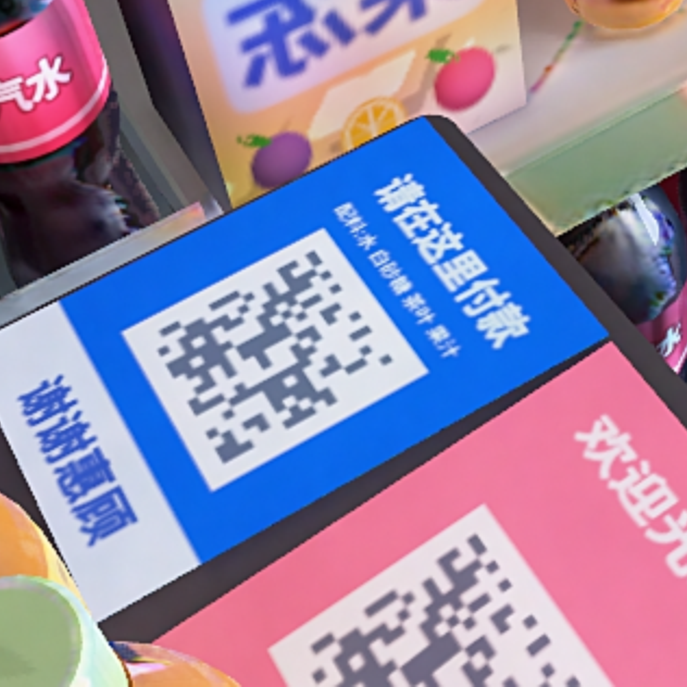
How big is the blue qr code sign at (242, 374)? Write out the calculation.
Real size ≈ 18.2 cm
Opposite edges: (30, 485), (521, 230)
Size in pixels = √((521 - 30)² + (485 - 230)²) = 553 px
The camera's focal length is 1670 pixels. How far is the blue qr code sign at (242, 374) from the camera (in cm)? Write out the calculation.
Depth = focal length · real size / size in pixels = 1670 · 18.2 / 553 = 55.0 cm
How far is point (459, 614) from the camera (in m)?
0.482
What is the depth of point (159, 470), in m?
0.529
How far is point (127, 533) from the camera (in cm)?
51.5
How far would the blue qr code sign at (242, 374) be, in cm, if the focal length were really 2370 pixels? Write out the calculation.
Depth = focal length · real size / size in pixels = 2370 · 18.2 / 553 = 78.0 cm
